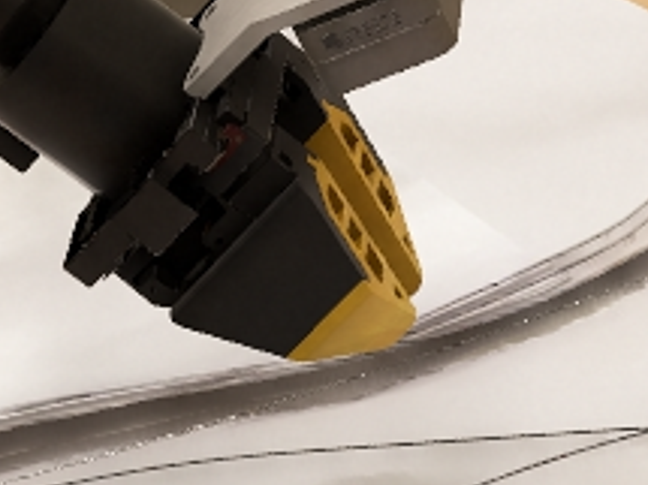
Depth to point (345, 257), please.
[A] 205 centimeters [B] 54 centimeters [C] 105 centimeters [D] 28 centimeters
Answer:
C
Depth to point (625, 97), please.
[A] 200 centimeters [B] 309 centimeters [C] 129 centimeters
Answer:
C
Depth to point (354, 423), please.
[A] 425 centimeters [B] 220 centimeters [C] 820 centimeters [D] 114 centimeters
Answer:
D
